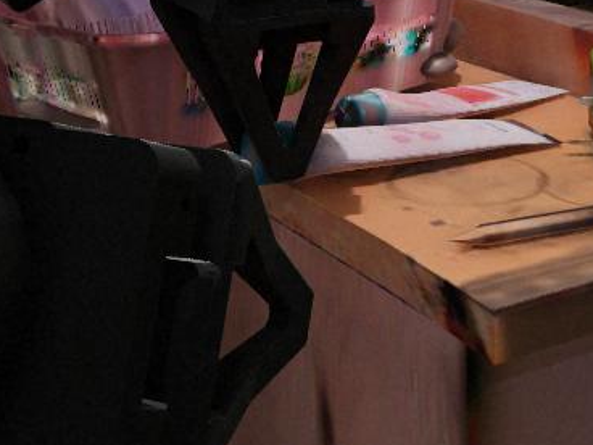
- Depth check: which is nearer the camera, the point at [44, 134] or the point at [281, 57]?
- The point at [44, 134]
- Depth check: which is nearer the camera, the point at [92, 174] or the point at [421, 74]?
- The point at [92, 174]
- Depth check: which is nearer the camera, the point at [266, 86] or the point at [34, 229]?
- The point at [34, 229]
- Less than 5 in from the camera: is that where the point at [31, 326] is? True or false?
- False
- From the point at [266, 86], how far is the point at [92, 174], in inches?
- 13.5 in
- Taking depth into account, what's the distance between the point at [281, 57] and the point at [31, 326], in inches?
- 13.6 in
